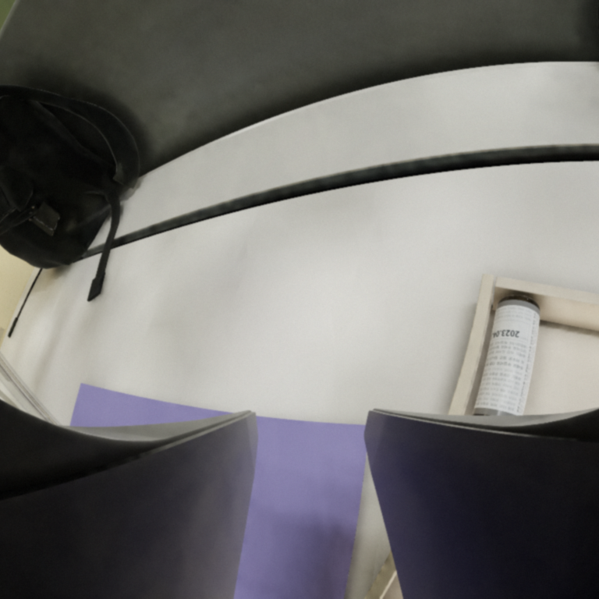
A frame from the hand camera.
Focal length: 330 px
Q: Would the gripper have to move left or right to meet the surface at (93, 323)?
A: Left.
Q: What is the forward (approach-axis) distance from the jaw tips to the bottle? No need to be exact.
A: 4 cm.
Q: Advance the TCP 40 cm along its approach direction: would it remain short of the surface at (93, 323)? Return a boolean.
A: False
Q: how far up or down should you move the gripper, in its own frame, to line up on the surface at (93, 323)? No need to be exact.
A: Down by 12 cm.
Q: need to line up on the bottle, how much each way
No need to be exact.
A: Right by 9 cm, up by 1 cm.
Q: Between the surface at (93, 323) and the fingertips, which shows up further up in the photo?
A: The surface at (93, 323).
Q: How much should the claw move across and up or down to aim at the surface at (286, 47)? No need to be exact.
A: Left by 1 cm, up by 20 cm.
